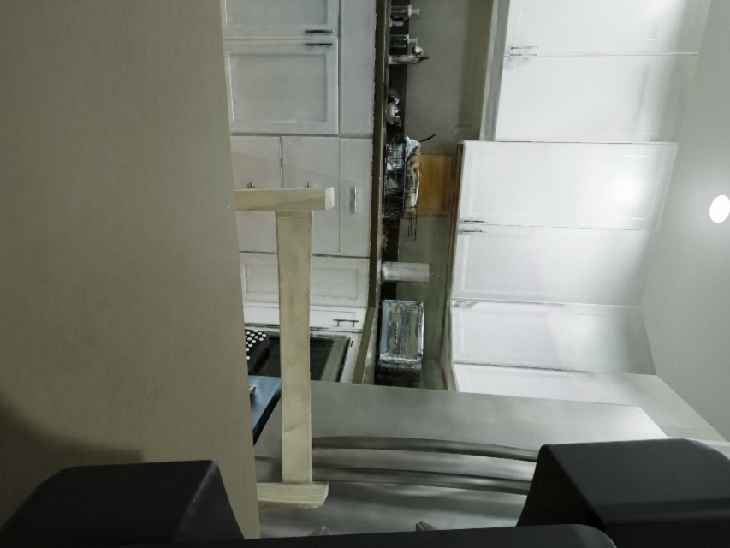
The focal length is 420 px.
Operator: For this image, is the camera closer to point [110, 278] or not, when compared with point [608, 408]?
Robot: yes
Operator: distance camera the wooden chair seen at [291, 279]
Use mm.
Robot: 564
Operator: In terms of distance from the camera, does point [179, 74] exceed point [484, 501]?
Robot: no
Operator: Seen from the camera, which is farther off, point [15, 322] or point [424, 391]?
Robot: point [424, 391]
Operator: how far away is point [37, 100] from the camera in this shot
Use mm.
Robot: 136
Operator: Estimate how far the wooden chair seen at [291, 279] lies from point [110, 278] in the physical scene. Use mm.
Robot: 389
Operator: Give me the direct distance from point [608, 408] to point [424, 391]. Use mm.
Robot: 544
